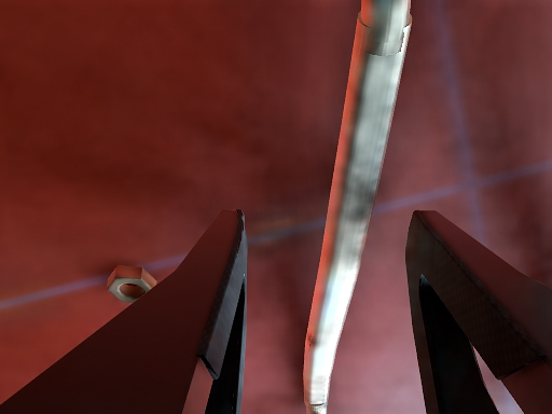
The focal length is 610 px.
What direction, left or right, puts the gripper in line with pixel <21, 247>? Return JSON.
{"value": "left"}
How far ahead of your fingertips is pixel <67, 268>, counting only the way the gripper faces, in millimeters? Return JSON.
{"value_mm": 10}
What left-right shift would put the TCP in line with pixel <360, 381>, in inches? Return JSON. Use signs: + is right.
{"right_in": 0.6}
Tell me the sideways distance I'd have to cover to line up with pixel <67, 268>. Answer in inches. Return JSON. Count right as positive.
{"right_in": -2.5}
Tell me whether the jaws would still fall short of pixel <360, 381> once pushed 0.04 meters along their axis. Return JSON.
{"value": false}
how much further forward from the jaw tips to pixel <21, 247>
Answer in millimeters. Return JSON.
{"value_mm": 9}
